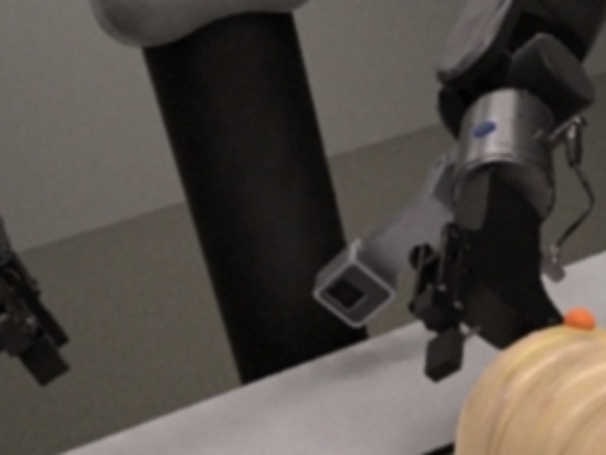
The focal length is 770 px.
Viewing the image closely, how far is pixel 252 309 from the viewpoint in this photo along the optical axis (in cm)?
65.0

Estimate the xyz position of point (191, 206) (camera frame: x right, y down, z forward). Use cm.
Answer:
(-9.5, -1.8, 65.3)

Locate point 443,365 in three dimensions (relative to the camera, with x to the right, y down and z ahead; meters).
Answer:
(0.058, 0.057, 0.313)

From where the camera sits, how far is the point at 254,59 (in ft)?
1.949

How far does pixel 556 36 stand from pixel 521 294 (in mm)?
244

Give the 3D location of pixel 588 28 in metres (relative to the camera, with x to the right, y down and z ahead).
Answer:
(0.195, -0.136, 0.531)

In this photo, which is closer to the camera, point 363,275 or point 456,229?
point 456,229

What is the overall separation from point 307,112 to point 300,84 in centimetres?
2.3

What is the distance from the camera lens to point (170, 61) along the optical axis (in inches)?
23.54

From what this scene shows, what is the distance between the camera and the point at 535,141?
0.441 m

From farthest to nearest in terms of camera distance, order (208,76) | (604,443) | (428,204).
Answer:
(208,76)
(428,204)
(604,443)

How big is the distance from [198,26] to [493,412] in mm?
382

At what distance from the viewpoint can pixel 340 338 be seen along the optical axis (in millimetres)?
668

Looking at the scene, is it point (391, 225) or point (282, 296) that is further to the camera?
point (282, 296)

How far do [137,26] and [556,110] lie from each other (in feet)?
0.981

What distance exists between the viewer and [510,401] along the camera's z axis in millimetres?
312

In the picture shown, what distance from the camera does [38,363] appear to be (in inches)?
13.34

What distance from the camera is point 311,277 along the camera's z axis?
0.645 meters

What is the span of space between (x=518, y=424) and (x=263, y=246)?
1.172 feet

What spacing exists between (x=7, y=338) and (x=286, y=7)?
37.3 cm

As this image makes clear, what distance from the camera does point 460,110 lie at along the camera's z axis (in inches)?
20.56

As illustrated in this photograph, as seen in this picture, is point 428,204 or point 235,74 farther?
point 235,74

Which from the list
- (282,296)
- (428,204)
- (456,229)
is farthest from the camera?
(282,296)
